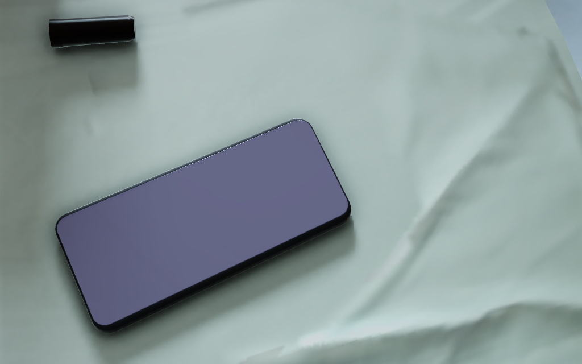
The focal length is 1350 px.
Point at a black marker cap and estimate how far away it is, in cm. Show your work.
Pixel: (86, 34)
Endpoints: (49, 33), (135, 27)
Span in the image = sqrt((135 - 49)^2 + (33 - 27)^2) = 86 px
Real span ≈ 4.8 cm
Distance = focal length * real span / span in the image = 1350 * 4.8 / 86 = 75.3 cm
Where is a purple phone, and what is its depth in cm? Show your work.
Pixel: (193, 234)
Endpoints: (74, 280), (329, 162)
Span in the image = sqrt((329 - 74)^2 + (280 - 162)^2) = 281 px
Real span ≈ 14.8 cm
Distance = focal length * real span / span in the image = 1350 * 14.8 / 281 = 71.1 cm
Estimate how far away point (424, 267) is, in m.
0.701
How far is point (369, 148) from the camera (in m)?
0.732
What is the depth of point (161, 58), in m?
0.759
